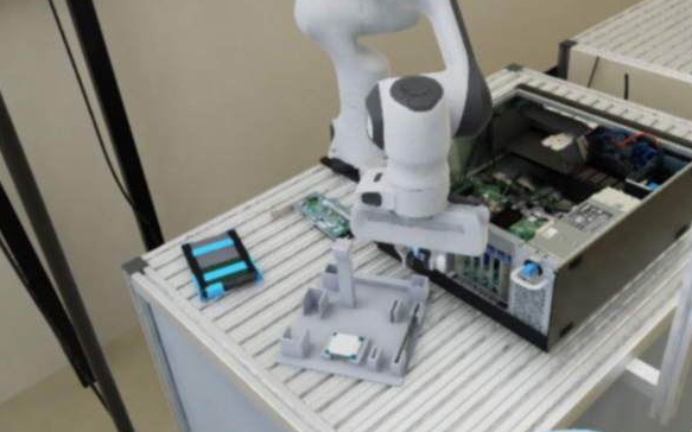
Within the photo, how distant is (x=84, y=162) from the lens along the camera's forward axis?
2.076m

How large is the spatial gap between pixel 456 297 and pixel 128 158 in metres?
1.159

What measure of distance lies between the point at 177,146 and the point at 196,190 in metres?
0.183

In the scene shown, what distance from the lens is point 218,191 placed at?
2.452 metres

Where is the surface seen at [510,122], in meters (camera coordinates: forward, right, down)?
(1.437, 0.334, -0.189)

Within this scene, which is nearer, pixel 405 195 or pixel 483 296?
pixel 405 195

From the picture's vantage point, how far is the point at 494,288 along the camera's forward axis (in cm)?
119.9

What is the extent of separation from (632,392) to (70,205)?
1601mm

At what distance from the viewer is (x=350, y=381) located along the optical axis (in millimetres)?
1093

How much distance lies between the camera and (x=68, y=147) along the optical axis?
202.5 cm

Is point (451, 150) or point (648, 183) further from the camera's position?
point (451, 150)

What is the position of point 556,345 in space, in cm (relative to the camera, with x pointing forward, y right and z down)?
(111.8, 33.2, 20.5)

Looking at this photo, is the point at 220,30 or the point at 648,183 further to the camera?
the point at 220,30

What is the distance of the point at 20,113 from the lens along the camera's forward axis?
189.9cm

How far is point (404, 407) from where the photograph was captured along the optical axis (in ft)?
3.424

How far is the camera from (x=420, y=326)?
1.169 metres

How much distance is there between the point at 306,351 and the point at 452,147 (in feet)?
1.722
